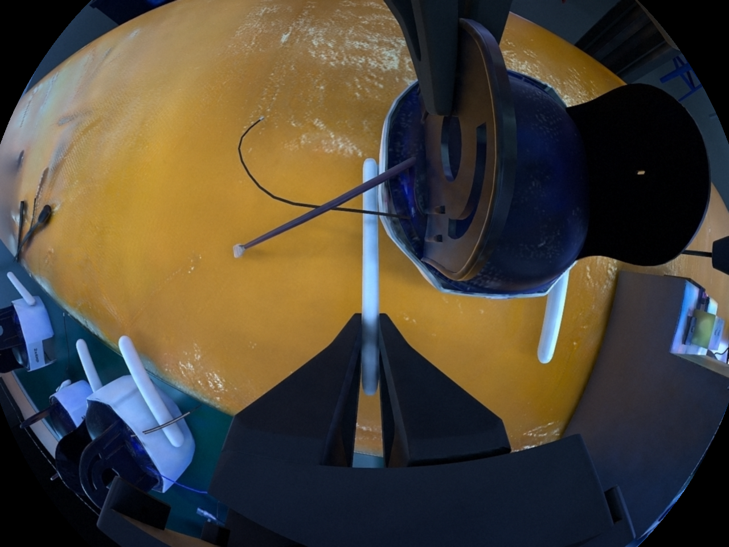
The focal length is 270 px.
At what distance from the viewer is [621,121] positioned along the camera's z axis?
56mm

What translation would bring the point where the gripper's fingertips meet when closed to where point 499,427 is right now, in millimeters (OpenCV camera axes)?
(22, 6, -77)

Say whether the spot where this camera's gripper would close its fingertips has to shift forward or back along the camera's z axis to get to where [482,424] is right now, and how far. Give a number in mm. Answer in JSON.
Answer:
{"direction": "back", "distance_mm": 76}

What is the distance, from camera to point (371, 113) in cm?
17.0

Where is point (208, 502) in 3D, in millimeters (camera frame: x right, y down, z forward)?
(-213, 312, 222)

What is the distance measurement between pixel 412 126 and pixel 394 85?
0.358ft

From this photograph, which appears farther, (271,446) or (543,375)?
(543,375)

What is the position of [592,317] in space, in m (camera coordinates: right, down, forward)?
(0.204, 0.040, 0.176)

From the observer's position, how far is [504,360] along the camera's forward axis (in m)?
0.183

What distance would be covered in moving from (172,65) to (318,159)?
0.727 ft

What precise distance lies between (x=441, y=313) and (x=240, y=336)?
152 millimetres

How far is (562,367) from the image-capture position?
7.14 inches

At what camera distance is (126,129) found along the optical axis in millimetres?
175

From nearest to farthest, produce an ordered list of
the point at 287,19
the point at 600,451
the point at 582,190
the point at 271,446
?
the point at 271,446 → the point at 582,190 → the point at 600,451 → the point at 287,19

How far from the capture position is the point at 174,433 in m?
0.176

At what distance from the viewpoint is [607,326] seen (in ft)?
0.576

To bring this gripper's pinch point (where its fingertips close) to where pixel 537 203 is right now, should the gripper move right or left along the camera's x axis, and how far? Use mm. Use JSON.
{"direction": "right", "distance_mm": 64}

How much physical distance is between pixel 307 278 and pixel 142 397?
0.694 feet

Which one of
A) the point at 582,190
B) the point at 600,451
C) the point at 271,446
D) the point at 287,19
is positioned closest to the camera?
the point at 271,446

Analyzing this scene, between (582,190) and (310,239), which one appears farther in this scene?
(310,239)

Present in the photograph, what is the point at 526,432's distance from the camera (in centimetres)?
18.9

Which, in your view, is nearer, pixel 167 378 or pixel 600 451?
pixel 600 451

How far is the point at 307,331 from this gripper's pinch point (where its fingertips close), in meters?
0.085

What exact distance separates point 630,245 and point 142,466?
364mm

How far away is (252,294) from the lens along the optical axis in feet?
0.606

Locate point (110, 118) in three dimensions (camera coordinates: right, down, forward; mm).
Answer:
(-303, -185, 174)

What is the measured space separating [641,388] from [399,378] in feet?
0.744
